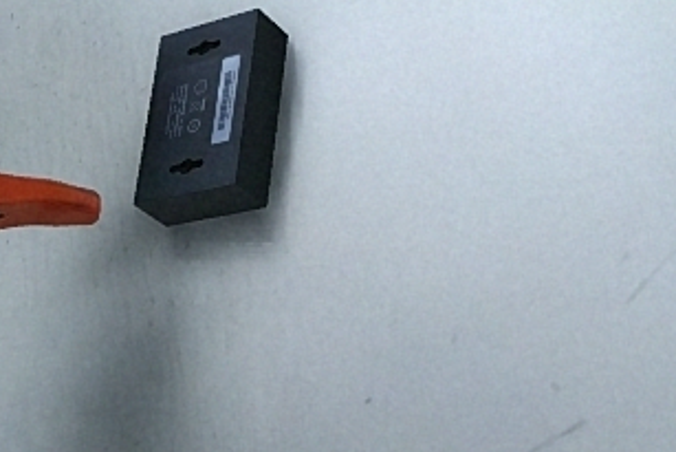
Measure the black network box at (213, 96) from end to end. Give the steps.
Physical size ≈ 8.7 cm
Edge pixels: (198, 220), (223, 18)
Apparent size = √((223 - 198)² + (220 - 18)²) = 204 px
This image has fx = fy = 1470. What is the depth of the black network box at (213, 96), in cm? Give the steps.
Distance from the camera = focal length · physical size / apparent size = 1470 · 8.7 / 204 = 62.7 cm
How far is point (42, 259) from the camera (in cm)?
66.6
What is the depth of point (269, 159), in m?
0.60
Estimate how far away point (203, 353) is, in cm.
58.4
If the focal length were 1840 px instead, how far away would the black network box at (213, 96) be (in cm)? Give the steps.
Distance from the camera = focal length · physical size / apparent size = 1840 · 8.7 / 204 = 78.5 cm
